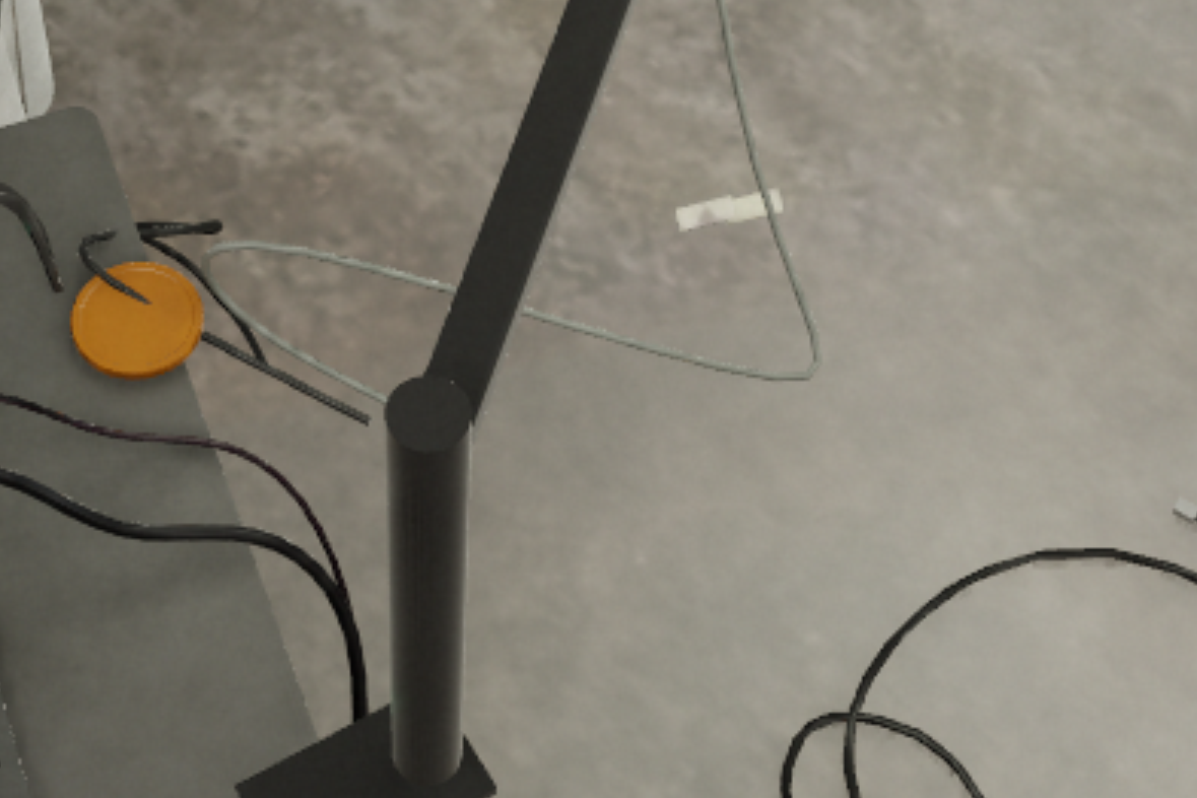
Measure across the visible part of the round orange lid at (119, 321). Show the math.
True span ≈ 6.8 cm
Edges: (70, 321), (203, 321)
Span in the image = 203 − 70 = 133 px
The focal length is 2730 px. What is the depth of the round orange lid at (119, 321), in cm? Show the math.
Depth = focal length × true span / span in the image = 2730 × 6.8 / 133 = 139.6 cm
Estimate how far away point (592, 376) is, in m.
2.350
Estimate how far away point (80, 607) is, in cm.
131.6
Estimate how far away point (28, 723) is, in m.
1.284
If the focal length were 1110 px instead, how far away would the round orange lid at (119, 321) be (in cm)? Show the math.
Depth = focal length × true span / span in the image = 1110 × 6.8 / 133 = 56.8 cm
